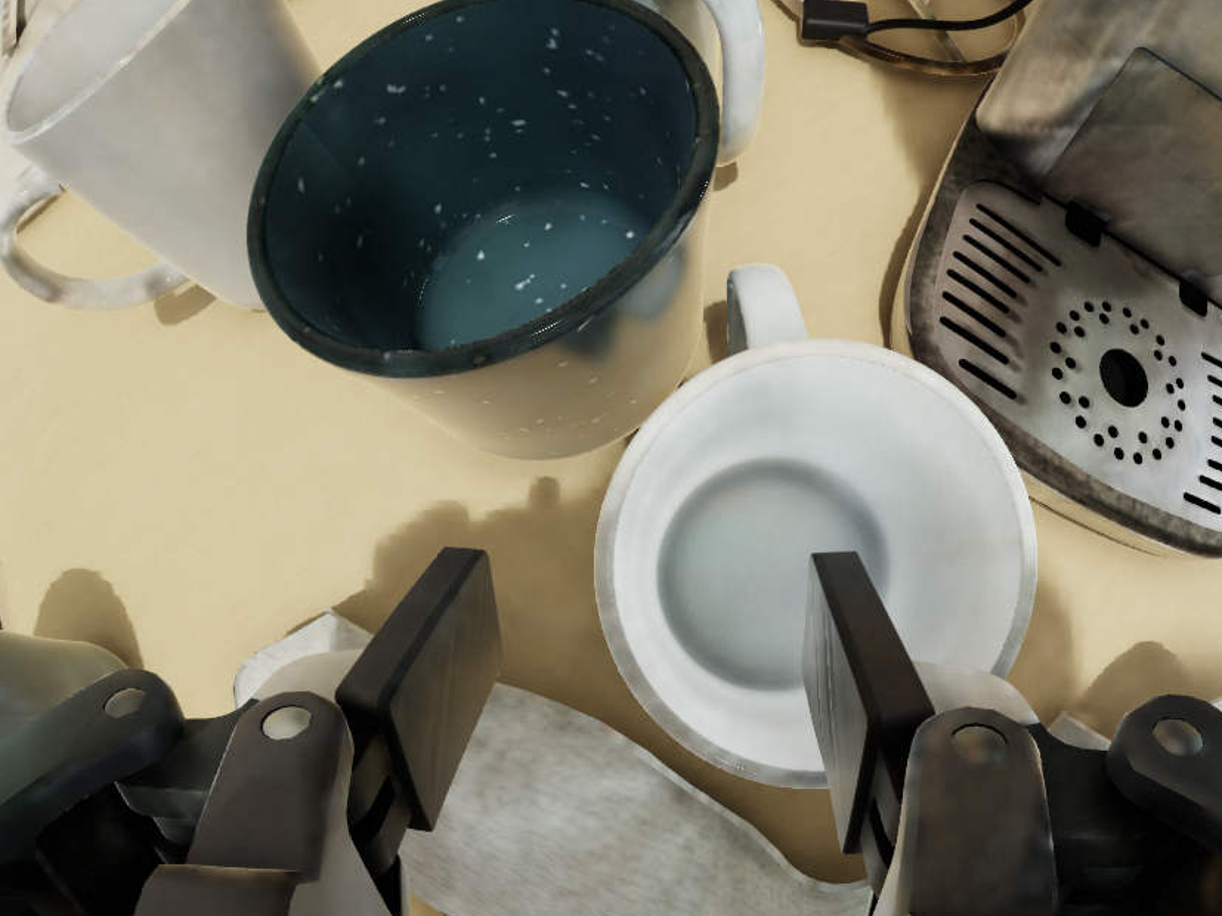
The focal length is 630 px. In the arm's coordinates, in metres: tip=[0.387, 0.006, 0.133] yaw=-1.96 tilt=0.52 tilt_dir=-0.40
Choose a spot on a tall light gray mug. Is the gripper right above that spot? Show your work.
Tall light gray mug: pixel (173, 155)
Going straight down, the gripper lands at: (669, 597)
Gap right in the image ≈ -0.128 m
Gap up in the image ≈ 0.098 m
Image right, in the arm's axes = (cos(yaw), sin(yaw)) = (cos(-1.96), sin(-1.96)) = (-0.379, -0.925)
Image up, in the arm's axes = (-sin(yaw), cos(yaw)) = (0.925, -0.379)
Move = gap right × image right + gap up × image up = -0.128 × (-0.379, -0.925) + 0.098 × (0.925, -0.379) = (0.139, 0.081) m
Goal = tip + move = (0.387, 0.006) + (0.139, 0.081) = (0.526, 0.087) m
Distance to move = √(0.139² + 0.081²) = 0.161 m
Lined up (within 0.02 m)? 0.161 ≥ 0.02, so no
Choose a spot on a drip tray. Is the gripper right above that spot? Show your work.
Drip tray: pixel (1085, 278)
Going straight down, the gripper lands at: (669, 597)
Gap right in the image ≈ 0.140 m
Gap up in the image ≈ 0.098 m
Image right, in the arm's axes = (cos(yaw), sin(yaw)) = (cos(-1.96), sin(-1.96)) = (-0.379, -0.925)
Image up, in the arm's axes = (-sin(yaw), cos(yaw)) = (0.925, -0.379)
Move = gap right × image right + gap up × image up = 0.140 × (-0.379, -0.925) + 0.098 × (0.925, -0.379) = (0.038, -0.167) m
Goal = tip + move = (0.387, 0.006) + (0.038, -0.167) = (0.425, -0.161) m
Distance to move = √(0.038² + (-0.167)²) = 0.171 m
Lined up (within 0.02 m)? 0.171 ≥ 0.02, so no
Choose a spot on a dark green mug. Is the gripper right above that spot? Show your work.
Dark green mug: pixel (452, 216)
Going straight down, the gripper lands at: (669, 597)
Gap right in the image ≈ -0.073 m
Gap up in the image ≈ 0.118 m
Image right, in the arm's axes = (cos(yaw), sin(yaw)) = (cos(-1.96), sin(-1.96)) = (-0.379, -0.925)
Image up, in the arm's axes = (-sin(yaw), cos(yaw)) = (0.925, -0.379)
Move = gap right × image right + gap up × image up = -0.073 × (-0.379, -0.925) + 0.118 × (0.925, -0.379) = (0.137, 0.023) m
Goal = tip + move = (0.387, 0.006) + (0.137, 0.023) = (0.524, 0.029) m
Distance to move = √(0.137² + 0.023²) = 0.139 m
Lined up (within 0.02 m)? 0.139 ≥ 0.02, so no
